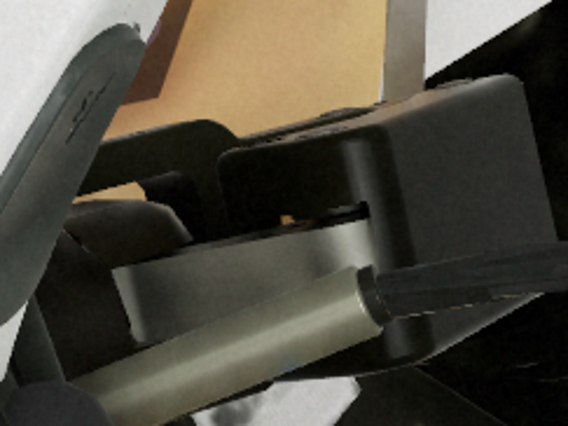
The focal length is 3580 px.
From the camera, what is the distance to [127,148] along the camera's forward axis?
435mm

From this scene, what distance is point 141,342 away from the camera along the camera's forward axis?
16.14 inches

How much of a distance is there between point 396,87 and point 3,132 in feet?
0.679

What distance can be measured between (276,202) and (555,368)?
399mm

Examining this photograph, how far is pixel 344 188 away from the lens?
0.398 metres

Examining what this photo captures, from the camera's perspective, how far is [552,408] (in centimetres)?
80.1

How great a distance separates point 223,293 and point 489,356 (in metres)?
0.390

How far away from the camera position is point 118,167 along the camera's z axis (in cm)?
43.4

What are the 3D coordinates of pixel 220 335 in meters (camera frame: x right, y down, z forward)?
(-0.006, 0.012, 0.345)

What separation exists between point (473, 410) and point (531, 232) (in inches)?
13.87

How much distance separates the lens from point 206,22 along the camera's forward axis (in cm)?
52.6

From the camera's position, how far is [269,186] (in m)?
0.403

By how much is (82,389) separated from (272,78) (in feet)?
0.586

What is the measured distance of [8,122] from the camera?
307mm

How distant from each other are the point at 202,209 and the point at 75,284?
0.161 ft

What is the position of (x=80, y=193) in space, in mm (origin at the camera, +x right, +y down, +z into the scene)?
(-24, -2, 431)

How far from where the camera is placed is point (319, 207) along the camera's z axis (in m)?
0.399

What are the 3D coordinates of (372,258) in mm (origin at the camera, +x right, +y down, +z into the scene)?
(10, 5, 400)
